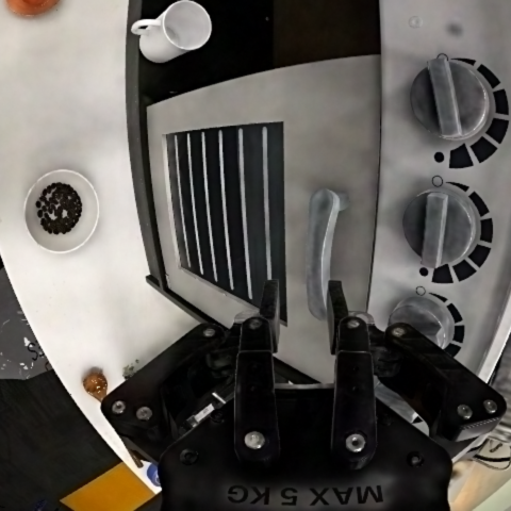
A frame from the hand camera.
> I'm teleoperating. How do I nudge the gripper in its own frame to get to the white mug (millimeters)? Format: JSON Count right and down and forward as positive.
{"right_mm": -162, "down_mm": -255, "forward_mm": 269}
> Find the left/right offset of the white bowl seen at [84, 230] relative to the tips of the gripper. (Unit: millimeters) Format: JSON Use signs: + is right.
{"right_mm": -322}
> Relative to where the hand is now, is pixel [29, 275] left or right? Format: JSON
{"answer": "left"}
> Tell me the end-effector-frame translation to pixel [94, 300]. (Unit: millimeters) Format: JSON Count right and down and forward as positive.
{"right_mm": -351, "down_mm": 155, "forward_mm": 209}
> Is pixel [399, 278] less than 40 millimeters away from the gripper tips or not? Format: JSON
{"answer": false}
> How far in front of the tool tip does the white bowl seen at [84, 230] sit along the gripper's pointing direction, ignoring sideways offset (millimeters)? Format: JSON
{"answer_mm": 205}
